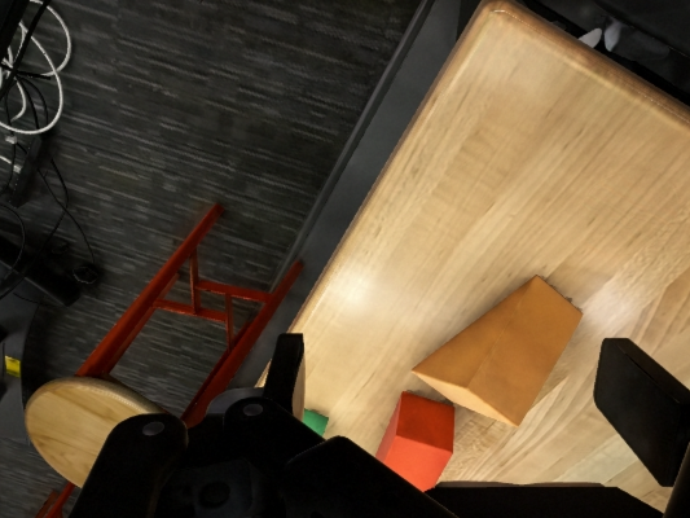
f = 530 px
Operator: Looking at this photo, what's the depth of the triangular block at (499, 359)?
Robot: 27.5 centimeters
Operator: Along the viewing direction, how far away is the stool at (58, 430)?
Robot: 99.4 centimeters
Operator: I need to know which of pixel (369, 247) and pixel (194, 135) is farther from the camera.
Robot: pixel (194, 135)
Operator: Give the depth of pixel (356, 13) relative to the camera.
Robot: 113.0 centimeters
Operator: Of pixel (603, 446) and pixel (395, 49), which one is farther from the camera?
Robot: pixel (395, 49)
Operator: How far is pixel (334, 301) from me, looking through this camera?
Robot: 32.3 centimeters
